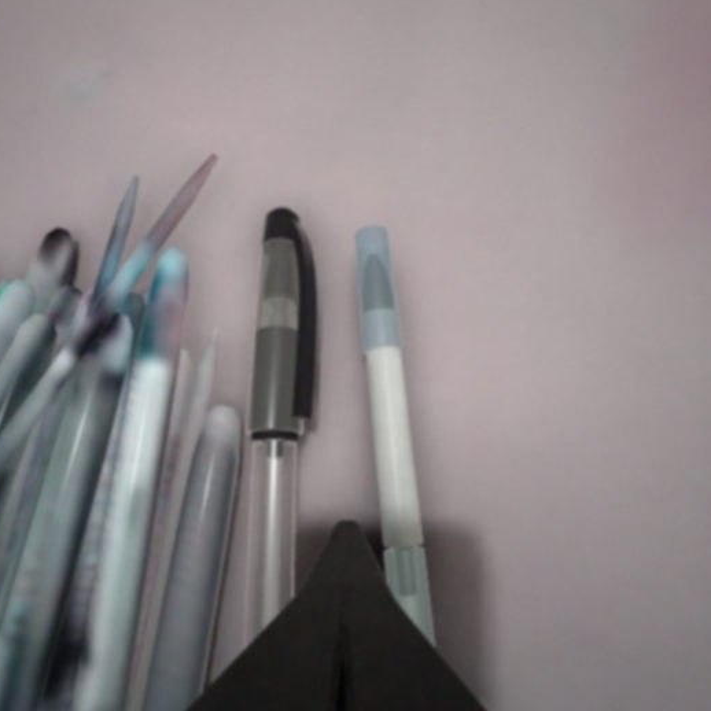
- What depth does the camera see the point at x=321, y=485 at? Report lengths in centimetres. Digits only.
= 11.9
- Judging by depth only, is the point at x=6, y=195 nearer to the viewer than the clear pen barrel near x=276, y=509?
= no
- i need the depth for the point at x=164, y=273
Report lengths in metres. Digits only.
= 0.119
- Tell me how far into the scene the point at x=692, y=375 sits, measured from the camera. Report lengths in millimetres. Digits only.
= 128
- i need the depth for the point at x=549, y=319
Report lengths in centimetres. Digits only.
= 13.3
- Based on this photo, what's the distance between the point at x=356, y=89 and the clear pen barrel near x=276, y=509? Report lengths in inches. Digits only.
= 5.1
